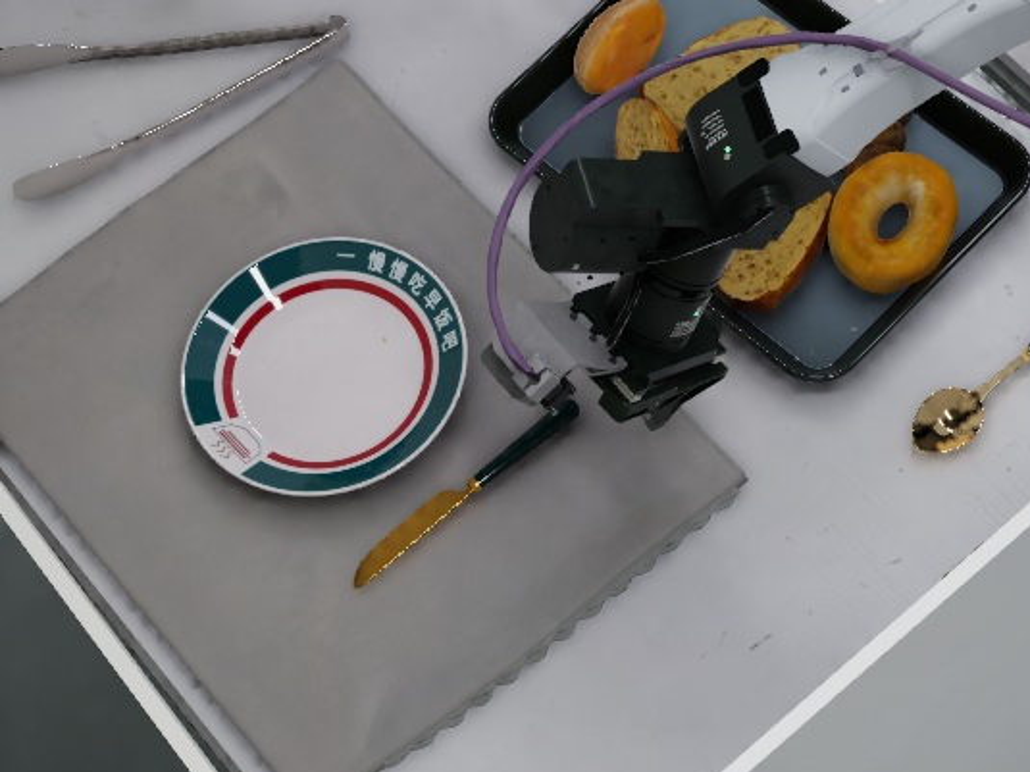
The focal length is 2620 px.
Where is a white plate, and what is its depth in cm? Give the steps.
Position in the image: (364, 351)
Edges: (223, 467), (425, 266)
Size in pixels = sqrt((425 - 223)**2 + (467 - 266)**2) = 285 px
Physical size ~ 20.1 cm
Distance = focal length * physical size / size in pixels = 2620 * 20.1 / 285 = 184.8 cm
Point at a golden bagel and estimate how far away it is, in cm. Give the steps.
Position in the image: (898, 183)
Edges: (859, 286), (923, 158)
Size in pixels = sqrt((923 - 859)**2 + (286 - 158)**2) = 143 px
Physical size ~ 10.1 cm
Distance = focal length * physical size / size in pixels = 2620 * 10.1 / 143 = 185.0 cm
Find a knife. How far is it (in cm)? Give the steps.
Position in the image: (540, 436)
Edges: (354, 576), (575, 401)
Size in pixels = sqrt((575 - 354)**2 + (576 - 401)**2) = 282 px
Physical size ~ 19.1 cm
Distance = focal length * physical size / size in pixels = 2620 * 19.1 / 282 = 177.5 cm
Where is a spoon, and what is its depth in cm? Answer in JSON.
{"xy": [953, 414], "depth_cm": 177.7}
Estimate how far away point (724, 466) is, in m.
1.77
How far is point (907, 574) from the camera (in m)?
1.74
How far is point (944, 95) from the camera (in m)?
1.86
